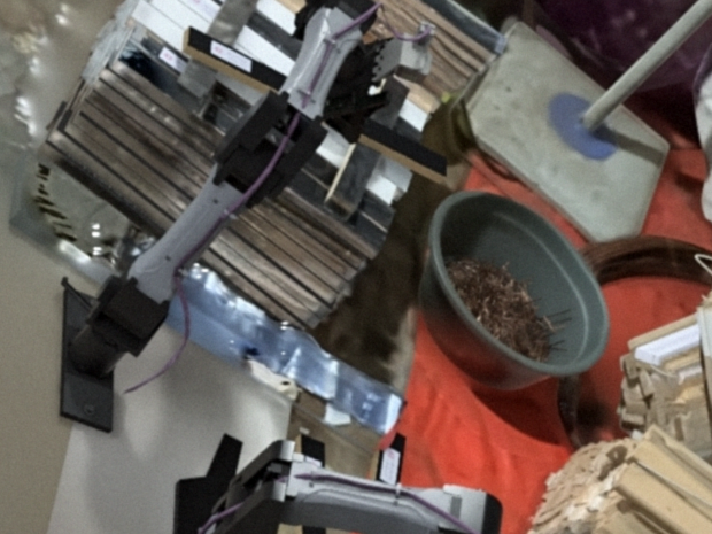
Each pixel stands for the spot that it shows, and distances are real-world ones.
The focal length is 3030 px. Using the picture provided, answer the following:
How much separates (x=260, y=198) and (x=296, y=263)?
374 millimetres

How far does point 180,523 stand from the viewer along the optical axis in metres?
3.86

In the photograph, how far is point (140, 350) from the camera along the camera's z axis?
12.742 ft

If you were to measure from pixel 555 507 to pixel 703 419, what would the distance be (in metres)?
0.32

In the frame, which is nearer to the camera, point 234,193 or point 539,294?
point 234,193

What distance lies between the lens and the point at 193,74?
4.03 m

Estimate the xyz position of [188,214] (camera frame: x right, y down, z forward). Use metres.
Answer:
(-0.209, -0.066, 3.802)

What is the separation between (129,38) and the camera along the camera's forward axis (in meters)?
4.03

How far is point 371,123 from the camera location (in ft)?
13.68

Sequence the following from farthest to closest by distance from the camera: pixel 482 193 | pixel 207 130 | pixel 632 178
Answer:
pixel 632 178, pixel 482 193, pixel 207 130

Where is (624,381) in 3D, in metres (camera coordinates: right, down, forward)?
(0.393, 0.169, 4.461)

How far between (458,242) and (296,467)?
3.886 feet

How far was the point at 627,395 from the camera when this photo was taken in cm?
447.2

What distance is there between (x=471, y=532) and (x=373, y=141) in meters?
0.96

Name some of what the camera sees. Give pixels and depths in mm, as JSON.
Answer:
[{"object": "grey basin", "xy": [517, 235], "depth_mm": 4510}, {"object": "flat rectangular panel", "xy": [582, 159], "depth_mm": 4782}]

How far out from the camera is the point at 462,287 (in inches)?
174.50

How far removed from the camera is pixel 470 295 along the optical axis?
4.41m

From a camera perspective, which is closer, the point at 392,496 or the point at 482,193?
the point at 392,496
